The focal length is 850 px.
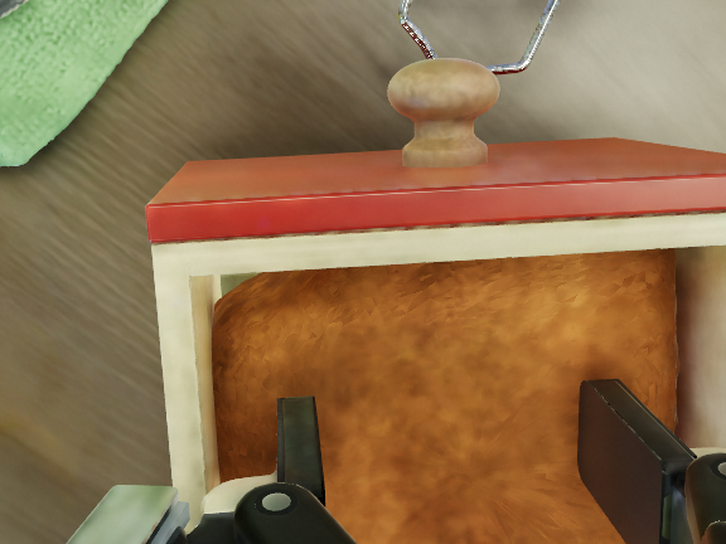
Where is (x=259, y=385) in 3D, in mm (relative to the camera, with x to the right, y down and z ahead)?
(-21, 23, 168)

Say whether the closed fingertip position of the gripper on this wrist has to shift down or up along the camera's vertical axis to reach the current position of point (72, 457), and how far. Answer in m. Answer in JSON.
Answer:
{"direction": "down", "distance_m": 0.023}

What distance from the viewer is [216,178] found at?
16.9cm

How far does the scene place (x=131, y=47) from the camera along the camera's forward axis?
0.715 feet

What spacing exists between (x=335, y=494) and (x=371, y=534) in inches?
0.52

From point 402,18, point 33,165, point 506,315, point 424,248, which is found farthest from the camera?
point 33,165

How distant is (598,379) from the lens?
167 millimetres

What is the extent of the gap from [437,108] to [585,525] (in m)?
0.092

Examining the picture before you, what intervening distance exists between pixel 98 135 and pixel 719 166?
0.150 m

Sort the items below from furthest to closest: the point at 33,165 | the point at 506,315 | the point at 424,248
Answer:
1. the point at 33,165
2. the point at 506,315
3. the point at 424,248

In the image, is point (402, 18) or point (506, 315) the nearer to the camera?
point (506, 315)

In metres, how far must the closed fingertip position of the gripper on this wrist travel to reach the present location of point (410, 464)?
0.014

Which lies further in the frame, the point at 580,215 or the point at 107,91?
the point at 107,91

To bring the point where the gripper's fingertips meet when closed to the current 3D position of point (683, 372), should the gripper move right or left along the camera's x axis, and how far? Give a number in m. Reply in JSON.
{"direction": "right", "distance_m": 0.054}

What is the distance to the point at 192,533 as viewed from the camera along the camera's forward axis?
0.124m

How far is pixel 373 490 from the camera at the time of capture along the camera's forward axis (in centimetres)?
18.0

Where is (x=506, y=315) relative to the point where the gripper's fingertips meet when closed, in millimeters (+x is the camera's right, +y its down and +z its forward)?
(12, -22, -4)

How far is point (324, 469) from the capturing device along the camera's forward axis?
0.572 feet

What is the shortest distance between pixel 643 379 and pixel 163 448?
5.41 inches

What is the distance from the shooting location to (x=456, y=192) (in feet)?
0.452

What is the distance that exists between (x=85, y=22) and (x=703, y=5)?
164 mm

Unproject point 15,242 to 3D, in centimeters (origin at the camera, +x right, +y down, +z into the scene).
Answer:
(-9.3, -0.8, 22.6)

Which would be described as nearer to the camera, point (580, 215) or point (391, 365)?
point (580, 215)

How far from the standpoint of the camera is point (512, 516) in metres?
0.181

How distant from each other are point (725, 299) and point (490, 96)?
0.200 ft

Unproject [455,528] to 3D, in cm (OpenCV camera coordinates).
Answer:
(2.0, 5.5, 18.3)

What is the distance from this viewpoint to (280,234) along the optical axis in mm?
138
